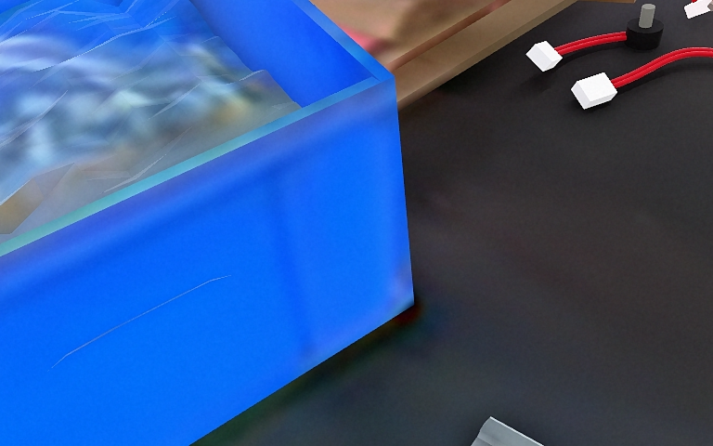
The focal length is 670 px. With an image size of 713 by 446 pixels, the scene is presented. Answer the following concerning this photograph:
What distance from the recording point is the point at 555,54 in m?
0.306

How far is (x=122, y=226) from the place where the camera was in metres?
0.143

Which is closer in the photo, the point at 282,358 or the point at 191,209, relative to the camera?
the point at 191,209

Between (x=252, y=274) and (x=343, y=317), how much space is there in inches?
1.65

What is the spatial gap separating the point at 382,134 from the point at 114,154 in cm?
8.7

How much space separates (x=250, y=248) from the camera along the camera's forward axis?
0.168 m

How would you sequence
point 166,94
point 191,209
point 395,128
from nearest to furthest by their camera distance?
point 191,209 < point 395,128 < point 166,94

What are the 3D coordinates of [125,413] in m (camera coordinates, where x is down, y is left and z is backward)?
(0.049, 0.059, -0.172)

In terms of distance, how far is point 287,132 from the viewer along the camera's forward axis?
0.511ft

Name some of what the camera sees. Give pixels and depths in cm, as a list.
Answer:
- red wired potentiometer (641,38): 32.2 cm

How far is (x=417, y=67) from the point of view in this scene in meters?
0.319

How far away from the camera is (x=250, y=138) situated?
0.499 ft

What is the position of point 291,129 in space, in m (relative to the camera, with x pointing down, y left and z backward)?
(-0.022, 0.015, -0.156)

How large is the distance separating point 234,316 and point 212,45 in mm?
115

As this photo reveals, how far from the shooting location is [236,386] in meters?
0.192

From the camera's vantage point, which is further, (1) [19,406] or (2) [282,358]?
(2) [282,358]

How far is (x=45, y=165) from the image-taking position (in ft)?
0.652
